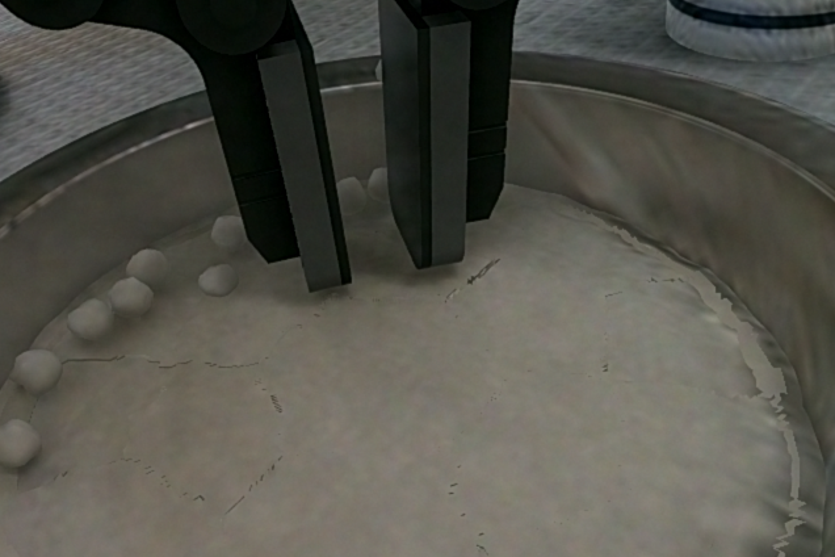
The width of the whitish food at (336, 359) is three centimetres.
